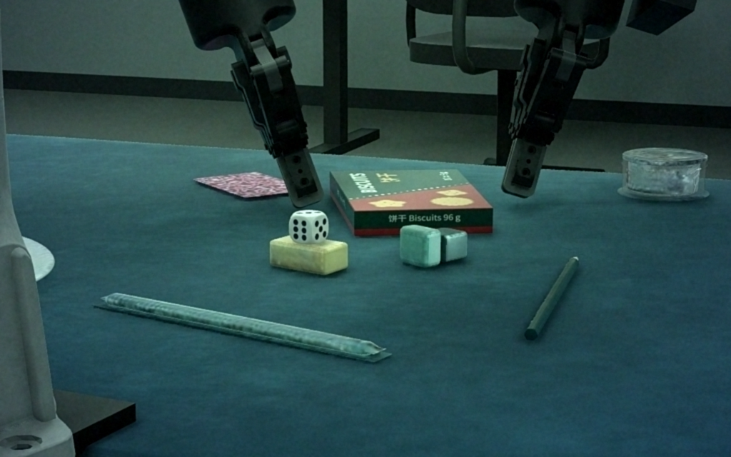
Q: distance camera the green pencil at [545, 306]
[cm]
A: 88.5
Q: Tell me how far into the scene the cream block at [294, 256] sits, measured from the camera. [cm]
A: 98.8
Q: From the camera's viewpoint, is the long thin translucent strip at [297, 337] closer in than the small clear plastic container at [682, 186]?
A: Yes.
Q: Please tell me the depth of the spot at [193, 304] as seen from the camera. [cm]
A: 91.6
